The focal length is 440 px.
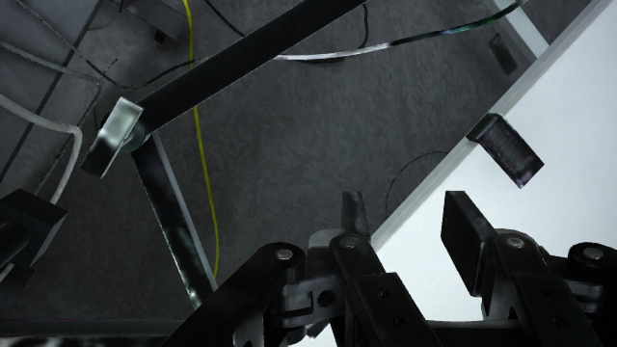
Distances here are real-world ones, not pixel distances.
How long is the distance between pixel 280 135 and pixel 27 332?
1.016 meters

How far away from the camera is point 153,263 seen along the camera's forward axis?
1303 mm

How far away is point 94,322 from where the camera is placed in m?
0.324

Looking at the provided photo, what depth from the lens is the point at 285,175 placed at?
132.1 centimetres

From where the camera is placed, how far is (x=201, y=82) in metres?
0.239

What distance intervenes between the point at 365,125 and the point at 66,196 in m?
0.881

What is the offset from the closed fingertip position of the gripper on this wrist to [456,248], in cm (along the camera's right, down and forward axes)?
(1.6, 1.0, -1.8)

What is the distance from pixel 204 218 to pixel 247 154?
0.230 meters

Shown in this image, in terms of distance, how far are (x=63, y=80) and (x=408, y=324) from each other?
50.16 inches

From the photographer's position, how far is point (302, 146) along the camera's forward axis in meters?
1.310

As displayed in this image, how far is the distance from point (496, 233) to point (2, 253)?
1.504ft

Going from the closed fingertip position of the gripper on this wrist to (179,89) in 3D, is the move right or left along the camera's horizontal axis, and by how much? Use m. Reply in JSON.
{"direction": "left", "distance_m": 0.106}

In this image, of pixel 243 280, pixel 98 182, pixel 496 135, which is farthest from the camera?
pixel 98 182

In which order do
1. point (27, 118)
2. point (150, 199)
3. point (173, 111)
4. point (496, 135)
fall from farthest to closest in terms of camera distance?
point (496, 135) → point (27, 118) → point (150, 199) → point (173, 111)

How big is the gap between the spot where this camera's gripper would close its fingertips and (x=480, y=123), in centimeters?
43.8

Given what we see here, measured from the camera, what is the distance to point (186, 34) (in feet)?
3.853

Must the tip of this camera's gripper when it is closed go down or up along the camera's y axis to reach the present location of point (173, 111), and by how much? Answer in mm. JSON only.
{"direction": "up", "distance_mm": 50}

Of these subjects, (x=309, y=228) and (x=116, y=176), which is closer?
(x=116, y=176)

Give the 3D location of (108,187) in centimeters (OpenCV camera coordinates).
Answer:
(-56.2, 3.9, 122.6)

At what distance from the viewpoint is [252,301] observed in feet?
0.329

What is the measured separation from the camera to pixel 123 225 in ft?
4.131

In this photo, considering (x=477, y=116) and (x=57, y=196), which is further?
(x=477, y=116)

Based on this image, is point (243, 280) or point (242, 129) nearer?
point (243, 280)

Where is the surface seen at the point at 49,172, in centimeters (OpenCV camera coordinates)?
(-40.5, -0.2, 68.3)

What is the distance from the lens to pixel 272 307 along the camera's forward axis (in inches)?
4.74

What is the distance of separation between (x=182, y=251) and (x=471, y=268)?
0.644ft

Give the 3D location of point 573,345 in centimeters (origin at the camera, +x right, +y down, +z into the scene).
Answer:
(4.9, 3.2, 8.2)
